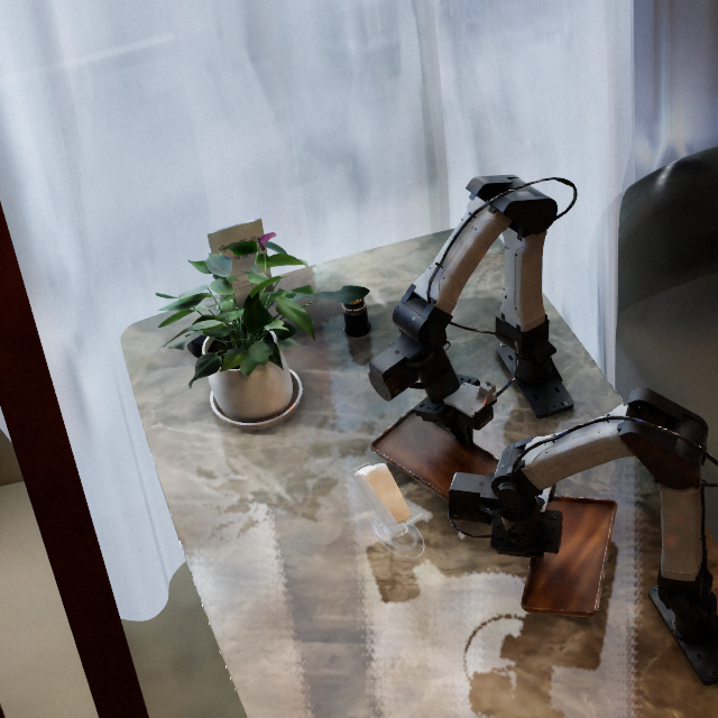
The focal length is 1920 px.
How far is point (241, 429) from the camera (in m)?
3.27
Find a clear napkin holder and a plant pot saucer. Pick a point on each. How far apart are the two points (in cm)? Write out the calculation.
Clear napkin holder: pixel (411, 542), depth ~ 304.0 cm
Plant pot saucer: pixel (295, 380), depth ~ 333.3 cm
Gap across the image ~ 32.7 cm
Depth gap = 333.3 - 304.0 = 29.3 cm
Distance = sqrt(gap across the image**2 + depth gap**2) = sqrt(32.7**2 + 29.3**2) = 43.9 cm
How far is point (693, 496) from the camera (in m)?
2.64
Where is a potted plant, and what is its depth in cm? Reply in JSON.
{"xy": [228, 352], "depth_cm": 318.1}
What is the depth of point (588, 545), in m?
2.95
